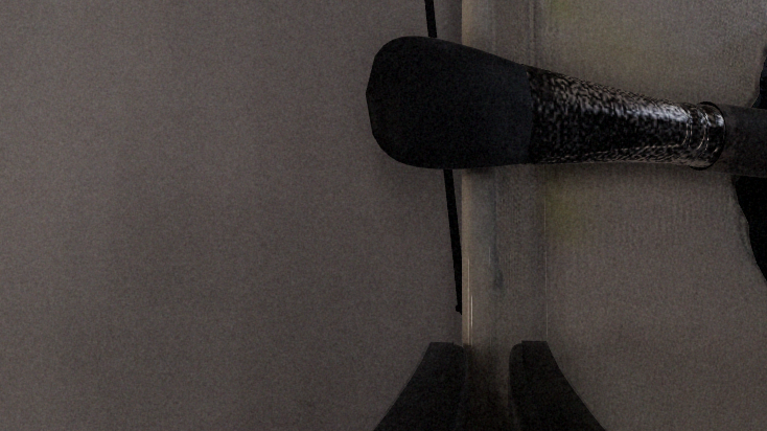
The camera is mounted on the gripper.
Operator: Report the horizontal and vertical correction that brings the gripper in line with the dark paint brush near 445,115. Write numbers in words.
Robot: seven millimetres left; forty-four millimetres up
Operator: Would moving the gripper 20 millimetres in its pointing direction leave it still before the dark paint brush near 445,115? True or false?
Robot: false
